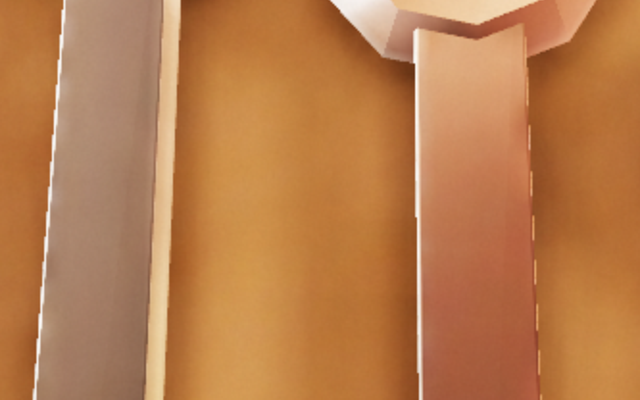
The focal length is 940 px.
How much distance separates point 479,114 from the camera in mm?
210

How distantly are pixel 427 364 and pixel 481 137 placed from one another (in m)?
0.052

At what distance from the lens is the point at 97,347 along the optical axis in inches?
7.98

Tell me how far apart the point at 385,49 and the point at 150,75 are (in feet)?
0.180

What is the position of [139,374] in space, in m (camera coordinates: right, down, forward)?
(-0.039, 0.037, 0.200)

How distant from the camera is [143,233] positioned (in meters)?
0.210

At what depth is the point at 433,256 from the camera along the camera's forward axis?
0.200 metres

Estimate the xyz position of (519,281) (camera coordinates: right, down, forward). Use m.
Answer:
(0.042, 0.017, 0.196)

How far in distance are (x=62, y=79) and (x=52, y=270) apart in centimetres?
4.6

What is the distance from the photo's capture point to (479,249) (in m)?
0.199

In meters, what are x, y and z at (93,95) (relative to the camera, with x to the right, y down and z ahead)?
(-0.052, -0.024, 0.223)

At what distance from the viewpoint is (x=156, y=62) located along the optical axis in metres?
0.224

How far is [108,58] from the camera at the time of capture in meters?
0.226

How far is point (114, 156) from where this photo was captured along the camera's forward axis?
8.55 inches

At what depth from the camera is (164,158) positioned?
22.1cm
